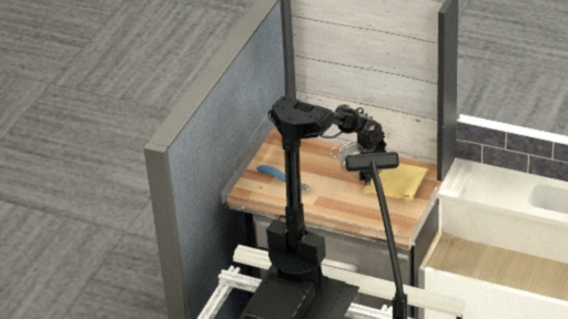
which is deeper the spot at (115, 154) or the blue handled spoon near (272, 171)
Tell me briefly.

The spot at (115, 154).

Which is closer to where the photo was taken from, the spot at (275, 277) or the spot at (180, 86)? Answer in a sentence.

Pretty sure it's the spot at (275, 277).

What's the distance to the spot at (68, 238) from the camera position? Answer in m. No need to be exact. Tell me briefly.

Around 4.0 m.

